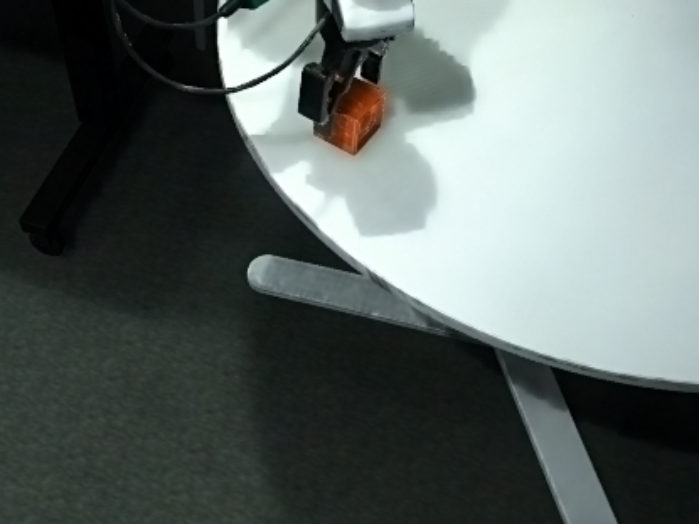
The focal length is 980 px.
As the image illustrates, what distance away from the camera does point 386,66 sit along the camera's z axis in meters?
1.147

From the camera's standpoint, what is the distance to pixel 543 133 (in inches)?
43.26

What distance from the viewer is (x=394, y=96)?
1.120 metres

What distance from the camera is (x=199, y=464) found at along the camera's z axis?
163.9cm

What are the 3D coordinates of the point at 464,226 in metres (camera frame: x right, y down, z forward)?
(0.115, -0.035, 1.019)

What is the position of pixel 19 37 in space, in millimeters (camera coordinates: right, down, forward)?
(-750, -511, 2192)

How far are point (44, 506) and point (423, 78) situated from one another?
0.957m

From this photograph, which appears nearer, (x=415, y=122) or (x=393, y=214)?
(x=393, y=214)

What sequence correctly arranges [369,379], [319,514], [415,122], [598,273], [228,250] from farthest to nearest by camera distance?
[228,250] > [369,379] > [319,514] > [415,122] > [598,273]

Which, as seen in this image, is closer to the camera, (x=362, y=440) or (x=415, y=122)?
(x=415, y=122)

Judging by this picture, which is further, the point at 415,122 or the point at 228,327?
the point at 228,327

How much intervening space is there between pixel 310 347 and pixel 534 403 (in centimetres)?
40.1

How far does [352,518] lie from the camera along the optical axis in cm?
160.5

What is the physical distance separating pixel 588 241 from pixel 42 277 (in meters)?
1.160

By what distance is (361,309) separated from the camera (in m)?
1.805

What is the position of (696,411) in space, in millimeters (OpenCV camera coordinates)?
(596, 261, 1762)

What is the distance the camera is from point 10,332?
1.758 metres

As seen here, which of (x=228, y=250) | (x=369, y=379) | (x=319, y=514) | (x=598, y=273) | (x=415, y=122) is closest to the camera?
(x=598, y=273)

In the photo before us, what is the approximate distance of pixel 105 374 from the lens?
1.723m

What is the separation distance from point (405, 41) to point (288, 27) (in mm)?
137

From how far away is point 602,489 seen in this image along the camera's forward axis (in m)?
1.638

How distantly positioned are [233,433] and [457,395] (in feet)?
1.313

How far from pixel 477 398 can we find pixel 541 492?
194mm
